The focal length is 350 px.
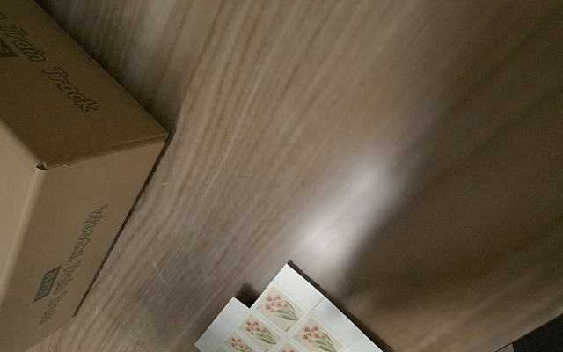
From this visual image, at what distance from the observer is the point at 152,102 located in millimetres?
191

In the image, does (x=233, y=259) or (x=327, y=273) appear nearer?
(x=327, y=273)

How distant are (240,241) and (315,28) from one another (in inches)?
4.48

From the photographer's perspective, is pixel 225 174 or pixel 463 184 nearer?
pixel 463 184

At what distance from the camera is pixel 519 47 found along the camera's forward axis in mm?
118

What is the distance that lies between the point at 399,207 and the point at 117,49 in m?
0.17

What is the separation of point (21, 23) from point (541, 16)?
0.23 meters

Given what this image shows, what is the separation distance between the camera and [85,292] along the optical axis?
0.27 metres

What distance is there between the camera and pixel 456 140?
134 mm

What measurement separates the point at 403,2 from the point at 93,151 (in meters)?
0.14

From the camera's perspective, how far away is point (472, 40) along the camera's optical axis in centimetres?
12.3

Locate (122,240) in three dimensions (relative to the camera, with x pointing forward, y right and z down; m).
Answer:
(0.233, -0.106, 0.043)

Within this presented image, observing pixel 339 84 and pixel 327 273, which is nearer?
pixel 339 84

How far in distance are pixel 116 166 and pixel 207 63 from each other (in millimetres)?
66

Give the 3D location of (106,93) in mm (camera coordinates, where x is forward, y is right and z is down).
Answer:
(177, -89, -42)

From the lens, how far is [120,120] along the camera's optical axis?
0.17 m

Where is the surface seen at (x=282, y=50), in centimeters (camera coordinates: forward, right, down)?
(15.3, 0.1, -5.5)

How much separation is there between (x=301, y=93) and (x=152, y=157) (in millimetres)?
88

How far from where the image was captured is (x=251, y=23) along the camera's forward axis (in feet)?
0.51

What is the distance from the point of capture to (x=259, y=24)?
15.4 centimetres

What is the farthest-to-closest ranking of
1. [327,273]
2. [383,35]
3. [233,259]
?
1. [233,259]
2. [327,273]
3. [383,35]

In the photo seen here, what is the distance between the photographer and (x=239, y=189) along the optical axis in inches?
7.18

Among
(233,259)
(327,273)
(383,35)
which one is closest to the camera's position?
(383,35)
